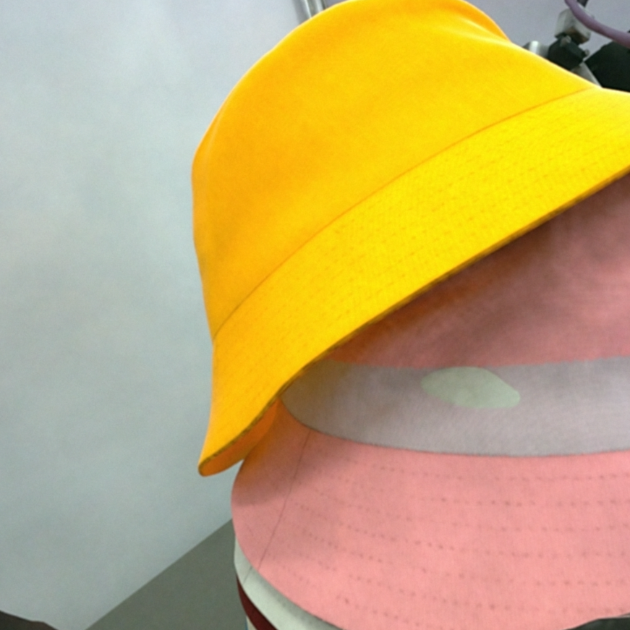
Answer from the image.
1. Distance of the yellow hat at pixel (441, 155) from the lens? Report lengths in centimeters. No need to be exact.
Roughly 17 cm from the viewpoint.
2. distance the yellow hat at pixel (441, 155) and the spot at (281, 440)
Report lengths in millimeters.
Roughly 111 mm.
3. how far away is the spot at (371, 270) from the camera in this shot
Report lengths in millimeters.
About 147 mm.
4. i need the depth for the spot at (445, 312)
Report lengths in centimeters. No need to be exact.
Its depth is about 16 cm.
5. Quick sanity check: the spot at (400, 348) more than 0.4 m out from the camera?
Nope.
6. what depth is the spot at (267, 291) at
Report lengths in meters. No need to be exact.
It's 0.18 m away.
